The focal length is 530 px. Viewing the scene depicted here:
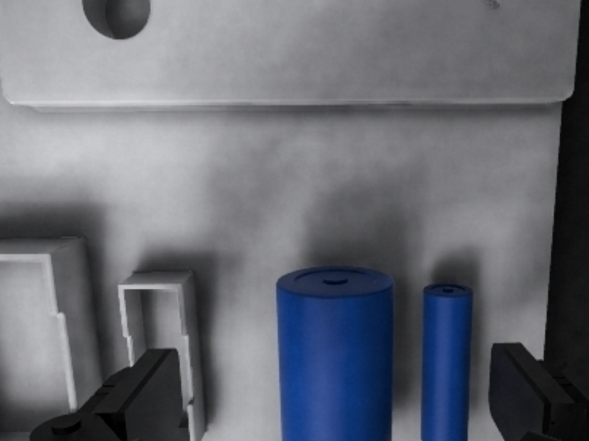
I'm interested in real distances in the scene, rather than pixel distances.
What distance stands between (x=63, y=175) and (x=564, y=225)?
0.154 meters

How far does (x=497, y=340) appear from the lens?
0.538 feet

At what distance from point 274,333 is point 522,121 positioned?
3.91 inches

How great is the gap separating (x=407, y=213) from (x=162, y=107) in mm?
77

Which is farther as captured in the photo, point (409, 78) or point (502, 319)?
point (502, 319)

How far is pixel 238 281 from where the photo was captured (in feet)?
0.549

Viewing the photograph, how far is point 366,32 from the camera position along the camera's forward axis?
0.140m

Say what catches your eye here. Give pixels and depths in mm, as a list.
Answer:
- thick blue cylinder [348, 340]: 134 mm
- thin blue cylinder [449, 419]: 154 mm

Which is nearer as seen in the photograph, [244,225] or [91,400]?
[91,400]

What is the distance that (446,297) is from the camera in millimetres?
148

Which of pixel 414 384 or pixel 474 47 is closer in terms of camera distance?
pixel 474 47

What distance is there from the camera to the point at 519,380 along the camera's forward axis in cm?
11.7

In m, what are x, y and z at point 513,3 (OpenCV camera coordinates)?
(0.057, -0.056, 0.136)

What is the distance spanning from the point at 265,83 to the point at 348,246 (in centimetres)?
5.3

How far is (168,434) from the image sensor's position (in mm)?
136

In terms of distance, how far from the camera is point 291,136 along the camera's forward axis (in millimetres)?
159

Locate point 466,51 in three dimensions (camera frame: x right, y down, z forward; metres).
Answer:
(0.045, -0.044, 0.139)

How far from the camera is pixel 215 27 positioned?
0.143 m
